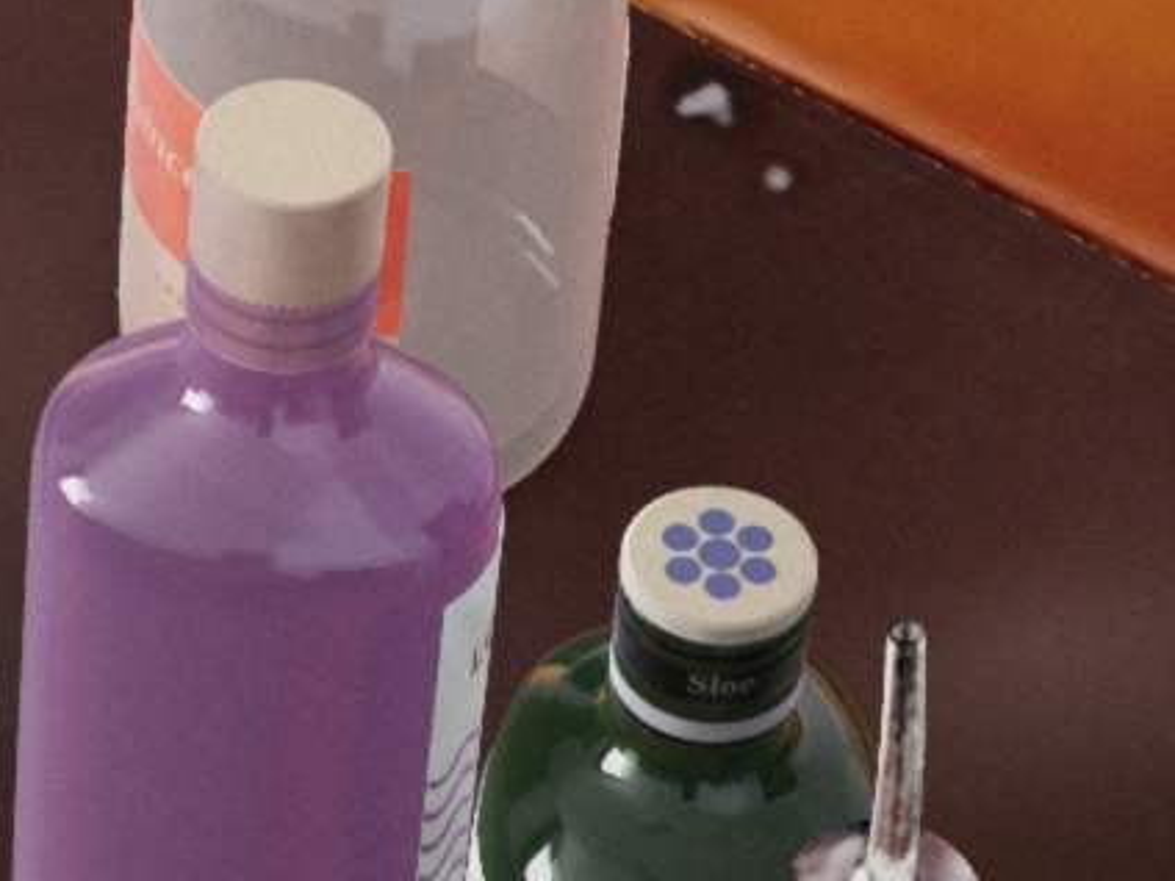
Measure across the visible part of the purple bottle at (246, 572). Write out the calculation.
Real size ≈ 8.0 cm
Edge pixels: (28, 563), (495, 583)
Size in the image = √((495 − 28)² + (583 − 563)²) = 467 px
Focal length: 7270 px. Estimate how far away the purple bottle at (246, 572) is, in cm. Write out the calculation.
Distance = focal length × real size ÷ size in the image = 7270 × 8.0 ÷ 467 = 124.5 cm
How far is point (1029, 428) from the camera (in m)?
1.471
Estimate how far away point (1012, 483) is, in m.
1.463
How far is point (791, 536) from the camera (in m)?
1.153
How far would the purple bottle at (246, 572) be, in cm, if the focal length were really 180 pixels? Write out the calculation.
Distance = focal length × real size ÷ size in the image = 180 × 8.0 ÷ 467 = 3.1 cm
